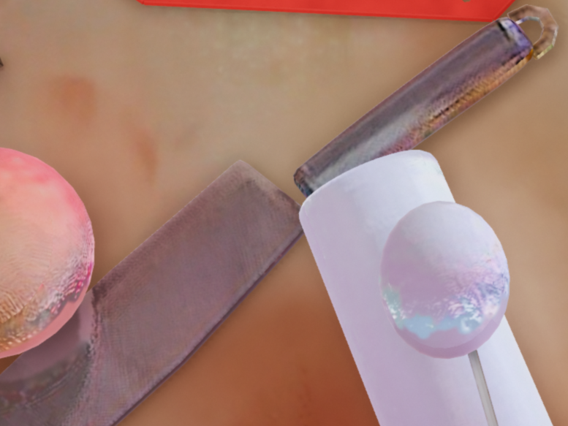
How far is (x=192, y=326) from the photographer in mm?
571

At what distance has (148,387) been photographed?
0.57 meters

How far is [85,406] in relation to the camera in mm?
573

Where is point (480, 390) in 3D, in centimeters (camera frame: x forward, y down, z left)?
(47.4, 5.3, -5.8)

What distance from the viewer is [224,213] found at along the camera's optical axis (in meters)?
0.58

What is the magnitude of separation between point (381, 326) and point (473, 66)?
4.00 inches

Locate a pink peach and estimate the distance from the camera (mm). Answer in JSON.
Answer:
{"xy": [0, 217], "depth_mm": 529}

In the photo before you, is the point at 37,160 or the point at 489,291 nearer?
the point at 489,291

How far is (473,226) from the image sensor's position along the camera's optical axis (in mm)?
450

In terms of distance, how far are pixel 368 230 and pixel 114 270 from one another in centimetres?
10.7

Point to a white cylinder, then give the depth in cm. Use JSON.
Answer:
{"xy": [441, 301], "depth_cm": 44.2}

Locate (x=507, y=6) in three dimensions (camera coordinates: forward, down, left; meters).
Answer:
(0.576, -0.074, -0.081)

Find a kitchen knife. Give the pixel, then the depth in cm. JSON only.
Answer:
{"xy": [46, 422], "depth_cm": 57.4}

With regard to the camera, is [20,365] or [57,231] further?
[20,365]

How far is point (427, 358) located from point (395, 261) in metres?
0.07

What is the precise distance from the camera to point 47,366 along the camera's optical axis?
0.58 meters

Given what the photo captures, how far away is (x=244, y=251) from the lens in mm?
573

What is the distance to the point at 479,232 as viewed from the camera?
449mm
